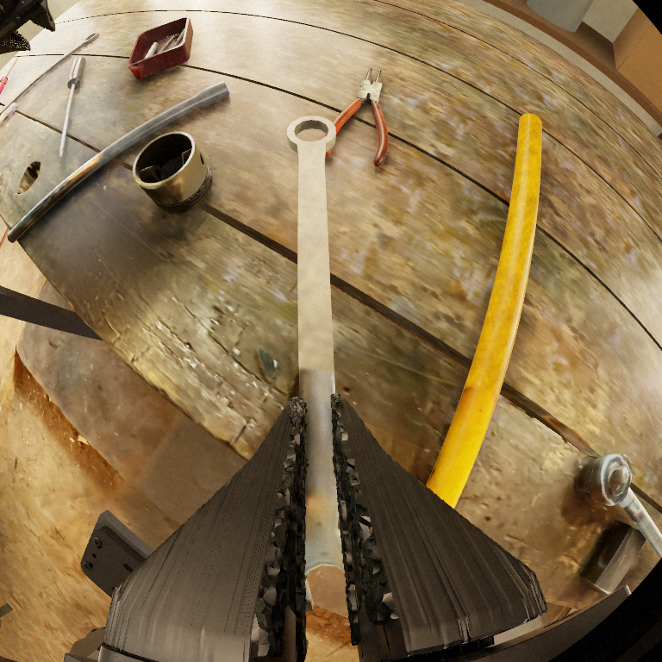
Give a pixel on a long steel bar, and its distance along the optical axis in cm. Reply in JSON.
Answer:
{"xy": [179, 109], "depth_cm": 24.4}

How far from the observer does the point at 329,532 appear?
0.295 ft

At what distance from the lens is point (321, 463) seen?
96 millimetres

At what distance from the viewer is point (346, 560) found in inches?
2.65

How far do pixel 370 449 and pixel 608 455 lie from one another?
250mm

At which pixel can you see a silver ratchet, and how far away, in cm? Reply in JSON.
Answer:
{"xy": [590, 471], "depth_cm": 18.6}

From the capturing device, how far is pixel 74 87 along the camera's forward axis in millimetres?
268

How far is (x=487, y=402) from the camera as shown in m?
0.190

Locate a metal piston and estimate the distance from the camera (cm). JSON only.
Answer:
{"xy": [175, 161], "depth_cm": 23.3}

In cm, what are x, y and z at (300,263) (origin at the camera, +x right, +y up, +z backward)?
(-1.1, 2.3, -11.0)

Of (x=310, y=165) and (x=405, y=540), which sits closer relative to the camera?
(x=405, y=540)

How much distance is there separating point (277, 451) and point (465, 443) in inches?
6.39

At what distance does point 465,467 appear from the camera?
7.20 inches

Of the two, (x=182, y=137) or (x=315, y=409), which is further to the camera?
(x=182, y=137)

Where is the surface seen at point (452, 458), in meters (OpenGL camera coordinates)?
(0.078, -0.081, -0.186)

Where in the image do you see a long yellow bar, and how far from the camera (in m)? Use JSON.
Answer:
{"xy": [502, 316], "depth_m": 0.200}

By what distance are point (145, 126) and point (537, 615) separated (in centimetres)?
38.5

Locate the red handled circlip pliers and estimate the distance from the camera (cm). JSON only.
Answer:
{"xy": [365, 90], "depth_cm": 25.2}

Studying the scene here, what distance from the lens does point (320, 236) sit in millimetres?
112

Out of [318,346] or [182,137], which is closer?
[318,346]

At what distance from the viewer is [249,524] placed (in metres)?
0.042

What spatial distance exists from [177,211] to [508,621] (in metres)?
0.289
